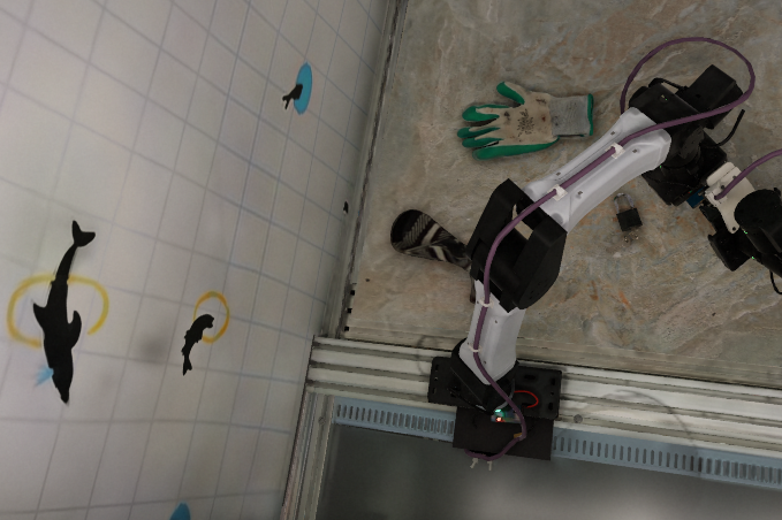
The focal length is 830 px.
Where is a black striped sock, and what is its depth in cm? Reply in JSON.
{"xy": [430, 237], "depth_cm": 136.1}
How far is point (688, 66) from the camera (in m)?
1.324
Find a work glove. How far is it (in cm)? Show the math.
Position in the image: (539, 108)
Endpoints: (521, 86), (530, 154)
Span in the image = sqrt((530 - 521)^2 + (154 - 86)^2) = 69 px
Real span ≈ 11.6 cm
Distance from the camera = focal length * real span / span in the image = 830 * 11.6 / 69 = 139.5 cm
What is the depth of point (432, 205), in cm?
138.5
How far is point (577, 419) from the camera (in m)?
1.195
